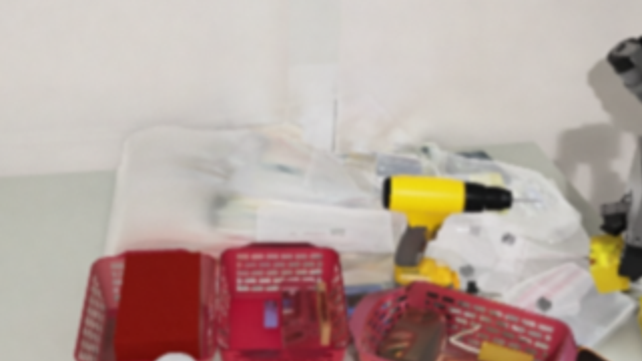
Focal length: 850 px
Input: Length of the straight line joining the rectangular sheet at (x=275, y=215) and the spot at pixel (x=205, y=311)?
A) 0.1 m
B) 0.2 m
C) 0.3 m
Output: B)
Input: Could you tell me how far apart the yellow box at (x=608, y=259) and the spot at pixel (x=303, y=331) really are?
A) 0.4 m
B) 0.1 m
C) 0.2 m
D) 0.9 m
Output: A)
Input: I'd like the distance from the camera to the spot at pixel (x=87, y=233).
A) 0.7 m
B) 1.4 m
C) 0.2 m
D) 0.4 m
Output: B)
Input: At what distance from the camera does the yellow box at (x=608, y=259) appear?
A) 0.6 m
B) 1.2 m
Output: B)
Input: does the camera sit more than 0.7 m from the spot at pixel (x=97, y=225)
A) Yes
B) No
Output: A)
